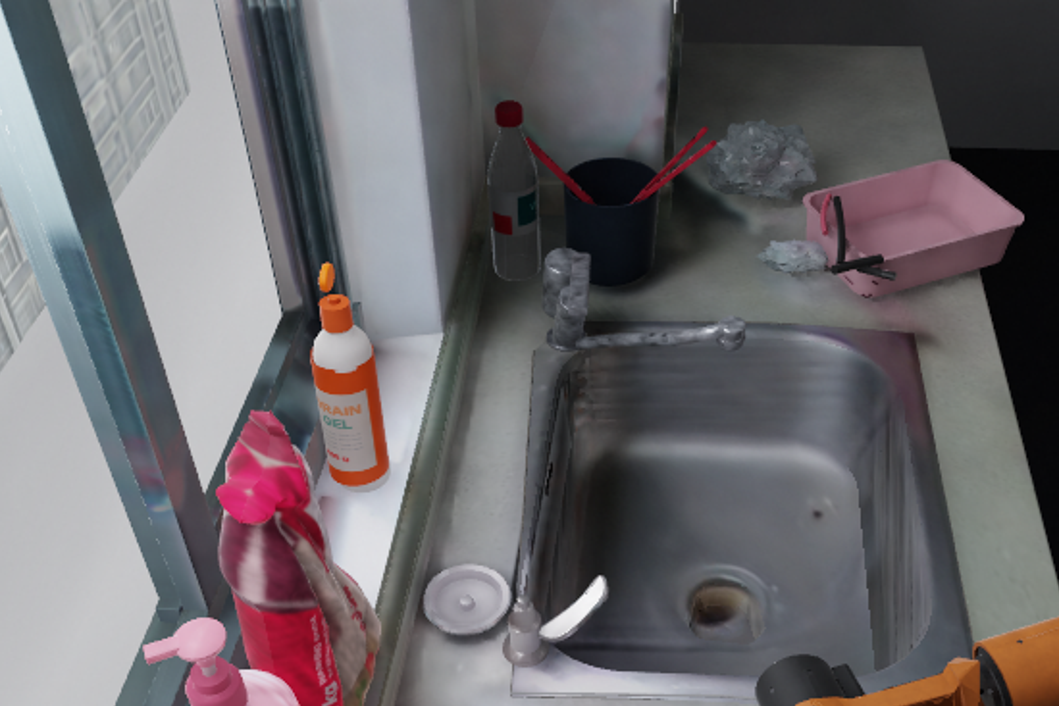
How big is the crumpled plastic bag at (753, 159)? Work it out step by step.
Real size ≈ 14.3 cm
Edges: (707, 159), (814, 159)
Apparent size = 814 - 707 = 107 px
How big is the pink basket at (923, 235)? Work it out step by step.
Real size ≈ 24.2 cm
Edges: (824, 249), (1008, 203)
Apparent size = √((1008 - 824)² + (249 - 203)²) = 190 px
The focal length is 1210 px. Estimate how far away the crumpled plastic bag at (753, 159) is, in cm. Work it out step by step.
Depth = focal length · real size / apparent size = 1210 · 14.3 / 107 = 161.7 cm
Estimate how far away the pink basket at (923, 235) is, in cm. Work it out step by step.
Depth = focal length · real size / apparent size = 1210 · 24.2 / 190 = 154.1 cm
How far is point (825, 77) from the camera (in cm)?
192.8
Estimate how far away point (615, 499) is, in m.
1.487
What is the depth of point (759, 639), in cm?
133.2
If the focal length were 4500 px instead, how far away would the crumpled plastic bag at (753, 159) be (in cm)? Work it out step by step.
Depth = focal length · real size / apparent size = 4500 · 14.3 / 107 = 601.4 cm
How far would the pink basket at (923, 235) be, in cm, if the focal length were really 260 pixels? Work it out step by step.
Depth = focal length · real size / apparent size = 260 · 24.2 / 190 = 33.1 cm
